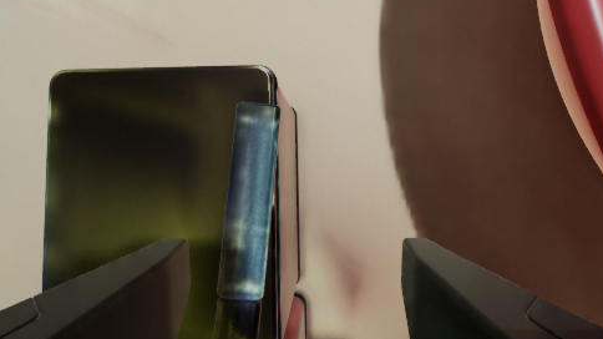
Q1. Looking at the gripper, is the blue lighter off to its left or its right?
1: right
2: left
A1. 2

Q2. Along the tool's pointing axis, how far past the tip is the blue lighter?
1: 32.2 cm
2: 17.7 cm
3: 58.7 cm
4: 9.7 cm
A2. 4

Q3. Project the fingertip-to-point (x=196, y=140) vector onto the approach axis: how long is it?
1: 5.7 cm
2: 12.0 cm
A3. 2

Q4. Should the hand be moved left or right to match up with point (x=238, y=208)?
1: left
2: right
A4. 1

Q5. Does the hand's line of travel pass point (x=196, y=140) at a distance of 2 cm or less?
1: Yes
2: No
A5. 2

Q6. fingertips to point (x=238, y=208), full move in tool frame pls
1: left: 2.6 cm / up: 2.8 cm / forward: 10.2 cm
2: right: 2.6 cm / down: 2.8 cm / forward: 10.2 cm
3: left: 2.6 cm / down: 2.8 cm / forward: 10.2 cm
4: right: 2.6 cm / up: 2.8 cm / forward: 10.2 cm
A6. 3

